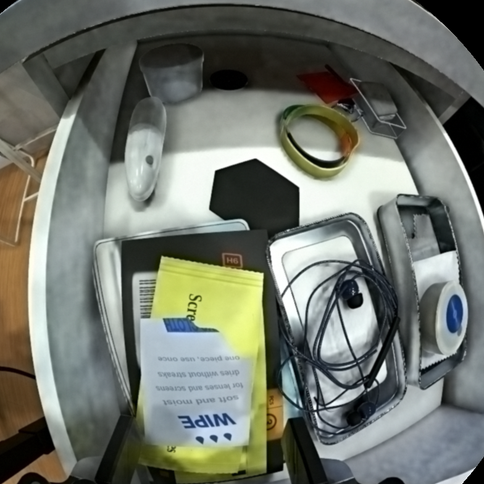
To get the tool pointing straight at the flat yellow sachet seen at column 231, row 300, which way do I go and by how much?
Answer:
1.0 cm to the right and 4.9 cm up
What's the camera depth reading for the flat yellow sachet seen at column 231, row 300?
Answer:
approximately 12.0 cm
distance camera the cloudy pot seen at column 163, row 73
Answer:
approximately 13.3 cm
From the hand camera, give the earphones's vertical offset from the gripper centerline.
Answer:
2.8 cm down
Where is the black disc vertically relative to where my hand is pointing, in the wrist camera image?
Answer:
23.7 cm up
so is point column 79, row 196 left of the tool tip or what
Answer:
yes
